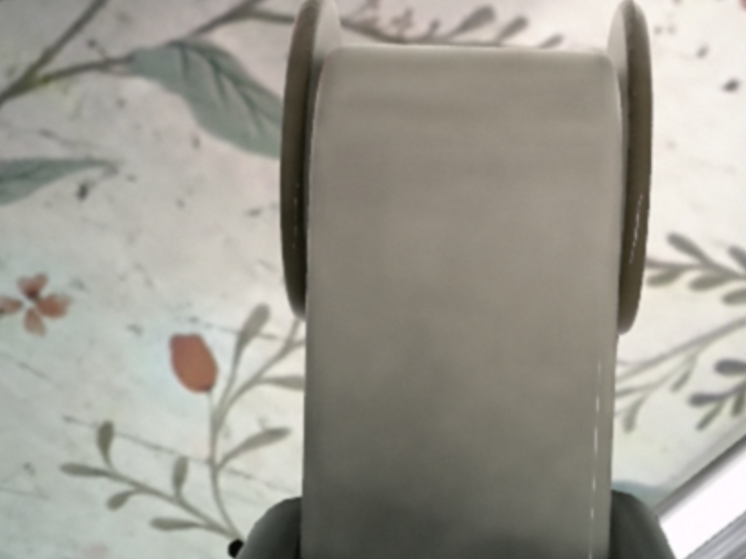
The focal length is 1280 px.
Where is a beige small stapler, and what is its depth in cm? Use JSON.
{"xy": [492, 233], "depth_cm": 8.5}
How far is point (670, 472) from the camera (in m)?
0.21
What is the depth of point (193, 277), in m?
0.20
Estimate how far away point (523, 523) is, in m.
0.09
